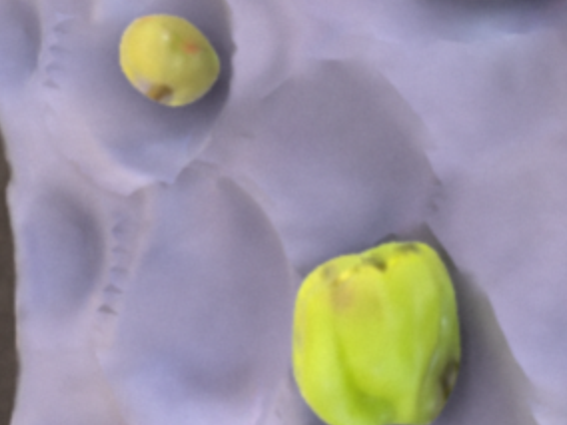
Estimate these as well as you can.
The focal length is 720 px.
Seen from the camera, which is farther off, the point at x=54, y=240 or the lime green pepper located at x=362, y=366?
the point at x=54, y=240
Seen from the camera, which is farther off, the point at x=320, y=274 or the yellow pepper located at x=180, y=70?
the yellow pepper located at x=180, y=70
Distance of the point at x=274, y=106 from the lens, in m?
~0.210 m
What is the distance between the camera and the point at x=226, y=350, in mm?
~238 mm
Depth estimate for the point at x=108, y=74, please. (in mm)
~254 mm
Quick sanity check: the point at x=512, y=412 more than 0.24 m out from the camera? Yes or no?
no
